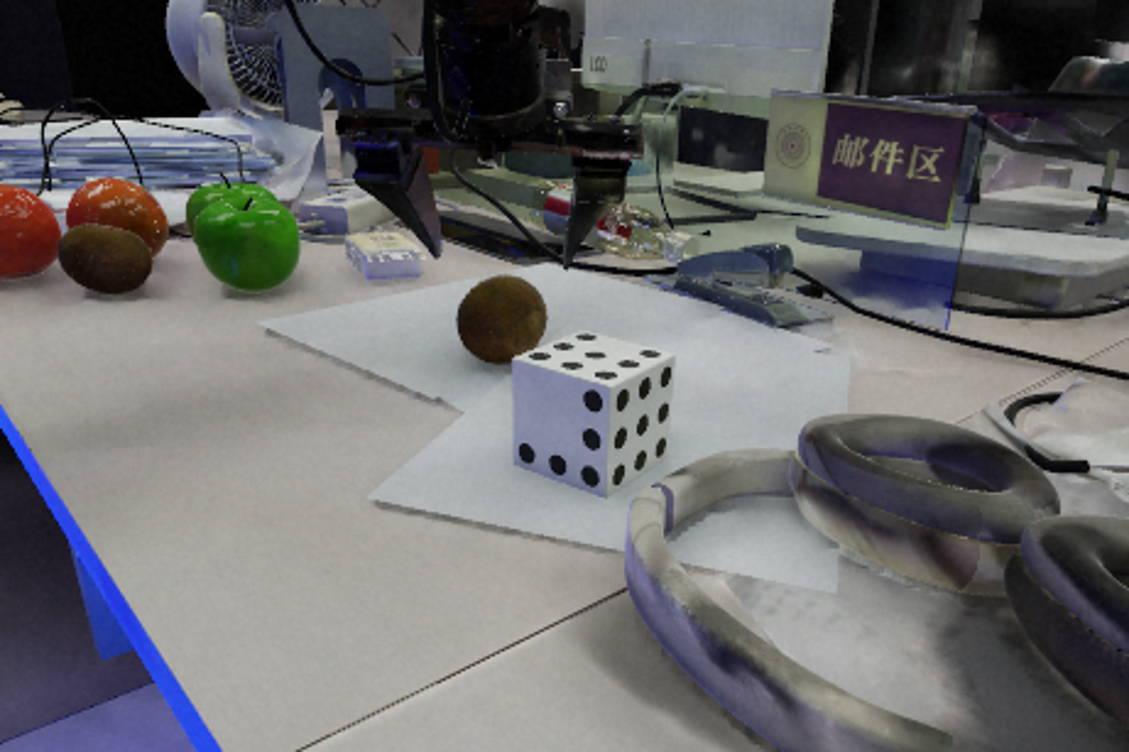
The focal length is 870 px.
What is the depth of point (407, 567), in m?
0.36
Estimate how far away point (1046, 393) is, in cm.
55.6
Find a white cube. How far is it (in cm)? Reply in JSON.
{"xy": [598, 422], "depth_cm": 39.7}
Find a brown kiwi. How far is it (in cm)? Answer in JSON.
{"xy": [513, 307], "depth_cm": 54.3}
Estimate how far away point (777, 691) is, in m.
0.26
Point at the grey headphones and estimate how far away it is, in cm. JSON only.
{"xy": [1125, 645], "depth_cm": 26.8}
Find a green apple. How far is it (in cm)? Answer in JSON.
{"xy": [233, 255], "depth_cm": 68.7}
